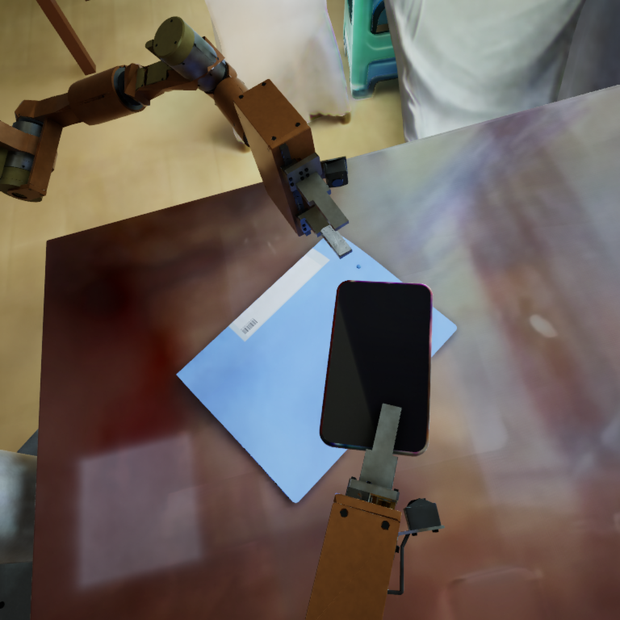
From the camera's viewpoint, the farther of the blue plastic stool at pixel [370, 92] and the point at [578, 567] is the blue plastic stool at pixel [370, 92].
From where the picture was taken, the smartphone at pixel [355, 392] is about 401 mm away.
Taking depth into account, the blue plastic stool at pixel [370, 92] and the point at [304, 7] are 527 mm apart.
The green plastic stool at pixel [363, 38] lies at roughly 1685 mm from the camera.
